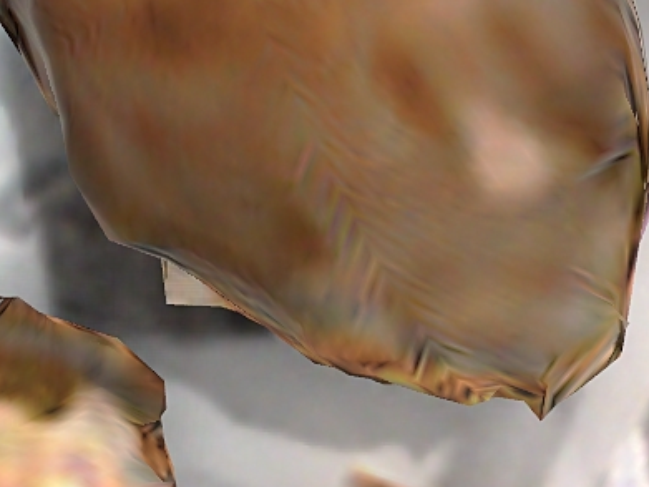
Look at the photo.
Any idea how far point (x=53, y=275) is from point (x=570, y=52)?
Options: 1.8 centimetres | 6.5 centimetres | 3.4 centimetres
6.5 centimetres
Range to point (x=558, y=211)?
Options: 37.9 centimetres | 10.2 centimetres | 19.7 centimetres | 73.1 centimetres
10.2 centimetres
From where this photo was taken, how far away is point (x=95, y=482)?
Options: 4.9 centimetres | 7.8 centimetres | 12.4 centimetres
12.4 centimetres
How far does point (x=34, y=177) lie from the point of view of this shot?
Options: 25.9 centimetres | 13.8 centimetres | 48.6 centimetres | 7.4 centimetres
13.8 centimetres
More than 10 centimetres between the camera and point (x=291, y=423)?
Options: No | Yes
Yes
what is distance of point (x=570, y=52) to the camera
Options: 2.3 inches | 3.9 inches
3.9 inches
